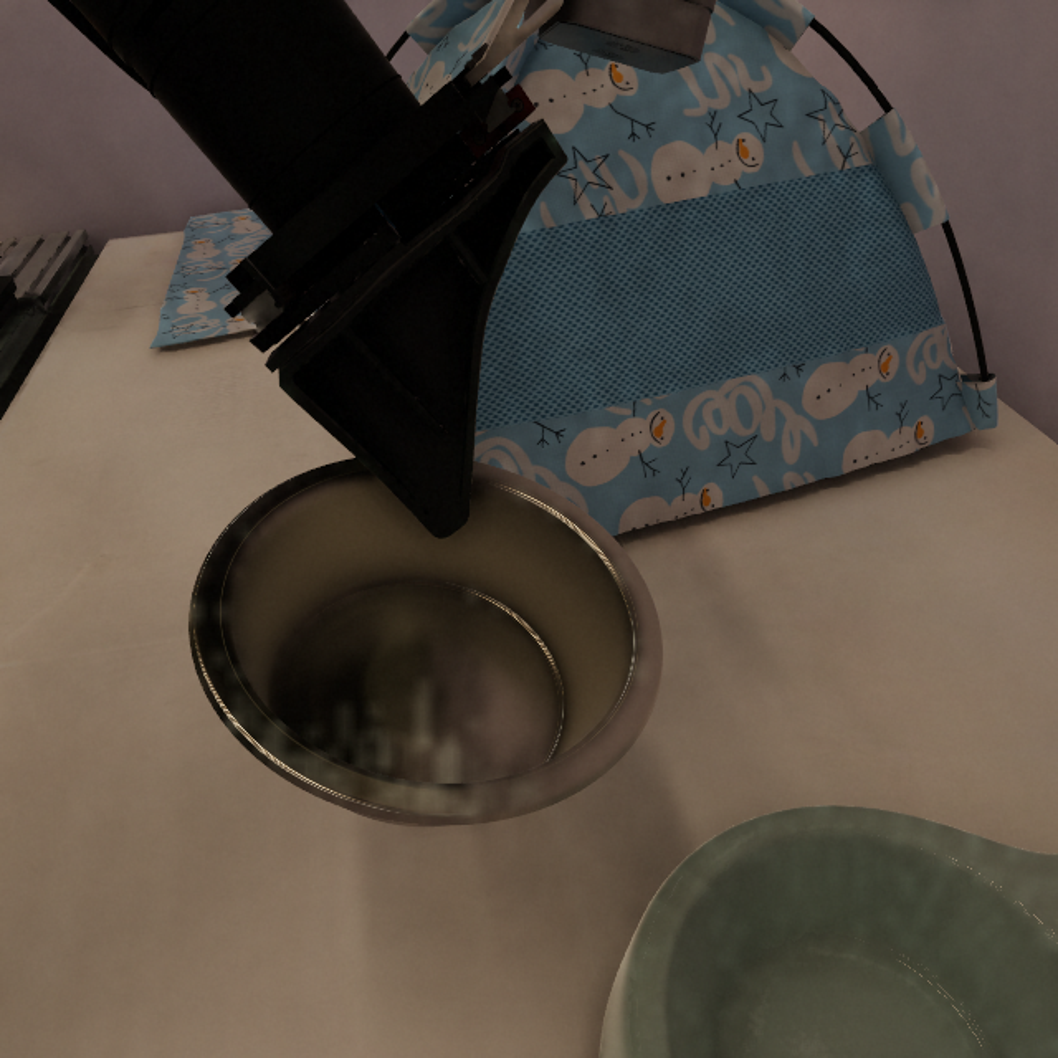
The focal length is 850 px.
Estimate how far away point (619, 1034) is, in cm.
24.8
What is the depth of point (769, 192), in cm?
45.2
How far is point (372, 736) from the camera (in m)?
0.253
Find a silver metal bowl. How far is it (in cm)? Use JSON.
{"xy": [323, 645], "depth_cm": 27.4}
